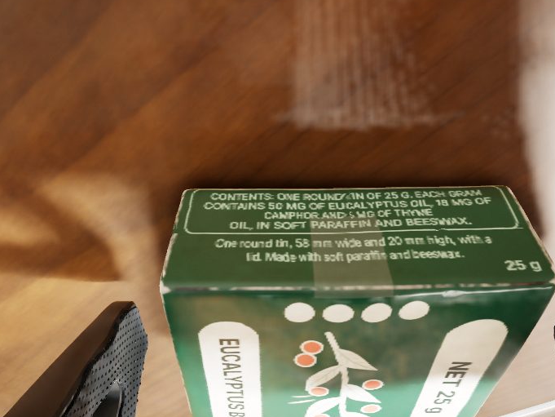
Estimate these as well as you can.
Give me the direct distance from the surface at (402,411) to the dark green small box at (362,357). In inches, please. Digits only.
Answer:
1.0
How far into the scene is the dark green small box at (362,357), counting from the camera in inches? Digits only.
Answer:
3.3
how far away is the surface at (244,169) from the camera in this shot
In inches, please. Digits only.
Answer:
3.5
What's the camera depth reading for the surface at (370,157) in inches? Digits only.
Answer:
3.4
Which is the more faraway one, the surface at (352,17) or the surface at (482,381)?
Answer:
surface at (482,381)
Are the camera and the surface at (269,321) separated by more than 7 inches? Reply YES or NO.
Answer:
NO
